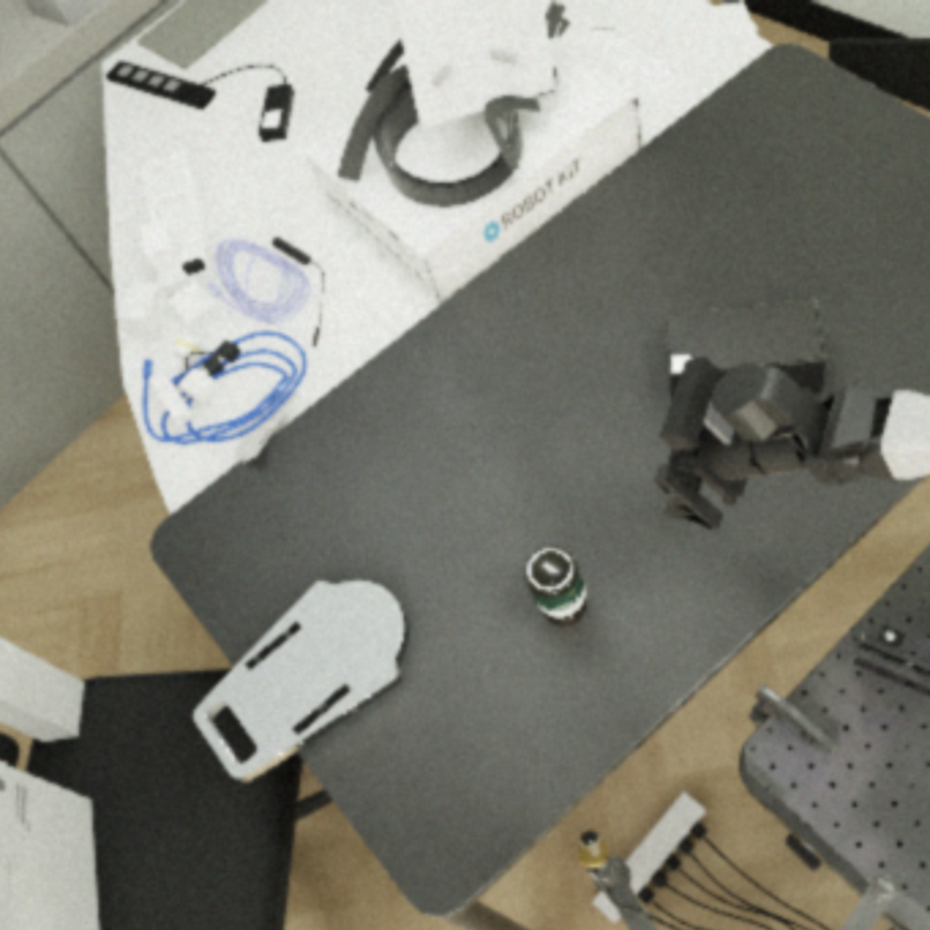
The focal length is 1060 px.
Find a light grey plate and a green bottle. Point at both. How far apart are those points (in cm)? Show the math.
Light grey plate: at (306, 680), depth ≈ 132.1 cm
Green bottle: at (563, 585), depth ≈ 122.1 cm
Difference across the image ≈ 34.2 cm
Depth difference = 132.1 - 122.1 = 10.0 cm
Total distance = √(difference across the image² + depth difference²) = √(34.2² + 10.0²) = 35.6 cm
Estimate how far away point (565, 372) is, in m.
1.502
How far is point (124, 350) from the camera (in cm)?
168.4
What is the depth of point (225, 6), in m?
2.050
